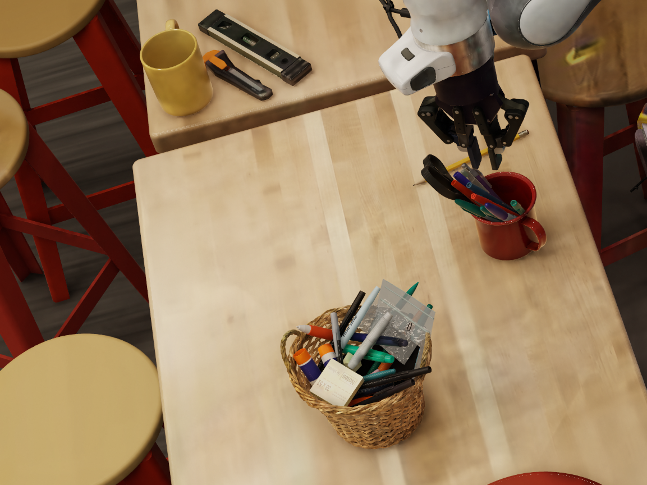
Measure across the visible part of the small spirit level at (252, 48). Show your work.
Physical size ≈ 4.3 cm
Opposite edges: (247, 58), (262, 34)
Size in the image = √((262 - 247)² + (58 - 34)²) = 28 px
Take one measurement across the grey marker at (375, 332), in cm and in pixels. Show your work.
Physical size ≈ 8.3 cm
Opposite edges: (349, 367), (391, 313)
Size in the image = √((391 - 349)² + (367 - 313)²) = 68 px
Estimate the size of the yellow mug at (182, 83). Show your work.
Physical size ≈ 12.8 cm
Opposite edges: (160, 32), (195, 113)
Size in the image = √((195 - 160)² + (113 - 32)²) = 88 px
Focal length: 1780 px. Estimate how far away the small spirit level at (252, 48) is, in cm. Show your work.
Distance from the camera = focal length · physical size / size in the image = 1780 · 4.3 / 28 = 273.4 cm
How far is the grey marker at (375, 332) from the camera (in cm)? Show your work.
Distance from the camera = focal length · physical size / size in the image = 1780 · 8.3 / 68 = 217.3 cm
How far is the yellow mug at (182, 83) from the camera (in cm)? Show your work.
Distance from the camera = focal length · physical size / size in the image = 1780 · 12.8 / 88 = 258.9 cm
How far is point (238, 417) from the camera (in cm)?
227.7
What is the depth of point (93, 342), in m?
2.844
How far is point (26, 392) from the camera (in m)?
2.812
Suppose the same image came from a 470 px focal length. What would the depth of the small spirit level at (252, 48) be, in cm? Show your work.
Distance from the camera = focal length · physical size / size in the image = 470 · 4.3 / 28 = 72.2 cm
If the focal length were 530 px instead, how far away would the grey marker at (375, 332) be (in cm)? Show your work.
Distance from the camera = focal length · physical size / size in the image = 530 · 8.3 / 68 = 64.7 cm
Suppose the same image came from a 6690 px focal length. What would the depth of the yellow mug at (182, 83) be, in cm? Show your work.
Distance from the camera = focal length · physical size / size in the image = 6690 · 12.8 / 88 = 973.1 cm
